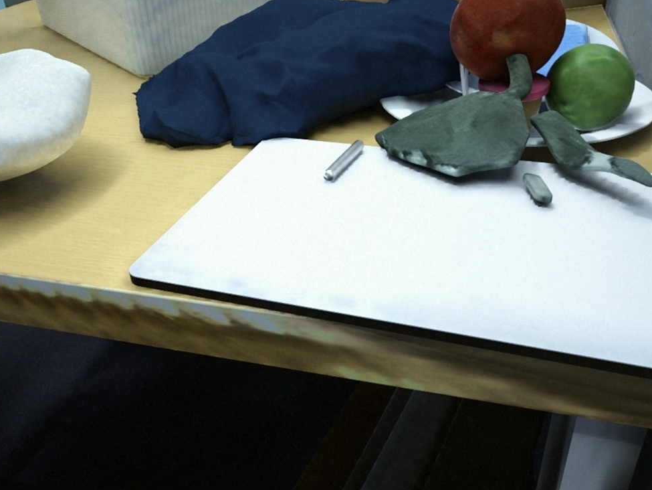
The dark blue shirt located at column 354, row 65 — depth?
The camera is separated from the dark blue shirt located at column 354, row 65 by 50 cm.
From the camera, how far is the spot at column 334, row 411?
The spot at column 334, row 411 appears at a camera distance of 125 cm.
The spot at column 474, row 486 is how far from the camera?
In this image, the depth of the spot at column 474, row 486 is roughly 62 cm.
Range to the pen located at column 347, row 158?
Relative to the camera, the pen located at column 347, row 158 sits at a depth of 45 cm.
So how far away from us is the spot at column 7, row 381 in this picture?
Looking through the camera, the spot at column 7, row 381 is about 136 cm away.
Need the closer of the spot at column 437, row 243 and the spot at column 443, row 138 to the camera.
Checking the spot at column 437, row 243 against the spot at column 443, row 138, the one with less depth is the spot at column 437, row 243.
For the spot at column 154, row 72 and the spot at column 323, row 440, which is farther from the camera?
As for the spot at column 154, row 72 and the spot at column 323, row 440, the farther away is the spot at column 323, row 440.
